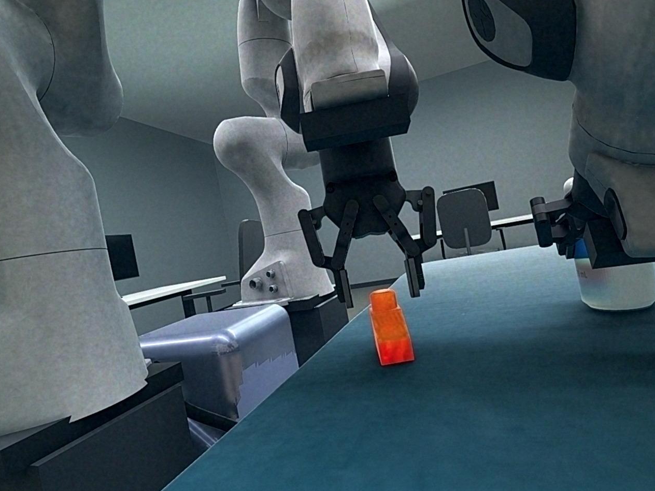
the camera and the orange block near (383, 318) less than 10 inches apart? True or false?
False.
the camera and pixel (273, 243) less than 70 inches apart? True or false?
True.
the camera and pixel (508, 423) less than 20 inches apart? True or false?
True.
